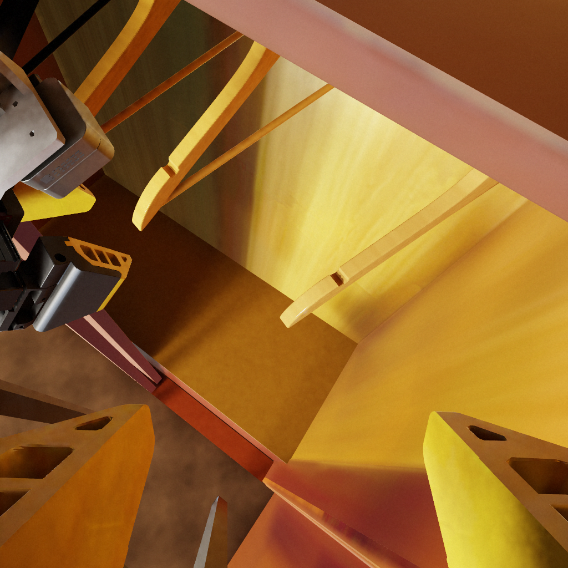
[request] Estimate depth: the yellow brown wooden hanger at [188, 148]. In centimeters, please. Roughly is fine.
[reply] Looks like 39 centimeters.
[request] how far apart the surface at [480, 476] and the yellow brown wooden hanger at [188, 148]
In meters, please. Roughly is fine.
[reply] The distance is about 0.38 meters.
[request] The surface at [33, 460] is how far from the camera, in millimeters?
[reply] Roughly 74 millimeters.
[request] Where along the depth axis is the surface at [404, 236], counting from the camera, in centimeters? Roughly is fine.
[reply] 37 centimeters.
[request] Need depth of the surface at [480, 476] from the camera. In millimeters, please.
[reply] It's about 70 millimeters away.
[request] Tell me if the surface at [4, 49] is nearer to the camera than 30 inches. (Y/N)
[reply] Y
